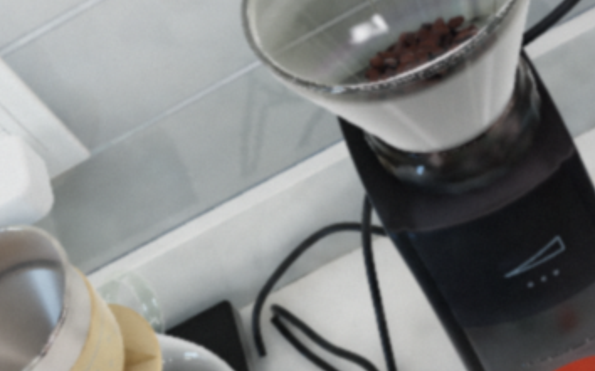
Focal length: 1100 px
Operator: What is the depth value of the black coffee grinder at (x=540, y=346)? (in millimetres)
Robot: 602
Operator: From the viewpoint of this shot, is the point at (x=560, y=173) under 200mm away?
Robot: nope
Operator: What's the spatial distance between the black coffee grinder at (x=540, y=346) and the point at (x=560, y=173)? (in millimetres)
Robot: 110
